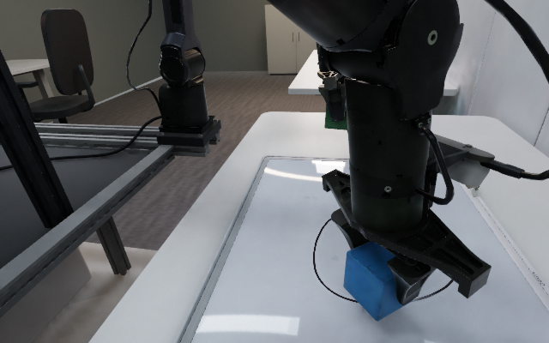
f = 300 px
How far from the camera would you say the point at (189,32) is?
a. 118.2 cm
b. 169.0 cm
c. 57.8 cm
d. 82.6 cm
c.
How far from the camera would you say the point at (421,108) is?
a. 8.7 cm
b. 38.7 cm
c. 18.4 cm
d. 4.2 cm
c.
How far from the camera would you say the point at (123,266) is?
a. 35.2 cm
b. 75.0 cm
b.
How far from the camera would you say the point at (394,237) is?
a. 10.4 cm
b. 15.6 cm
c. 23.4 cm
c.
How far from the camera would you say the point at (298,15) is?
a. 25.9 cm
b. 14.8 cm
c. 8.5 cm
b.
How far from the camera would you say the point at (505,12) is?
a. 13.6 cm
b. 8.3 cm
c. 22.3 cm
a.
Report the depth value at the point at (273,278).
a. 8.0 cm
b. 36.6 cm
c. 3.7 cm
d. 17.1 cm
b.
